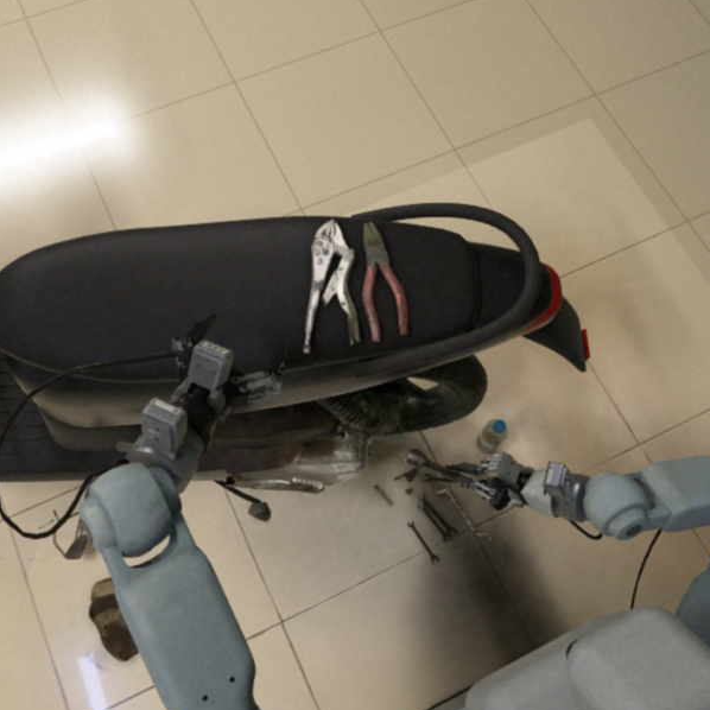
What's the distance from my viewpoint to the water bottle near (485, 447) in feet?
6.5 feet

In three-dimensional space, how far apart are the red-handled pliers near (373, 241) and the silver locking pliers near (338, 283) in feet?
0.3 feet

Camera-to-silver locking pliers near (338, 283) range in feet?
4.0 feet

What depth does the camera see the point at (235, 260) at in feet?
4.2 feet

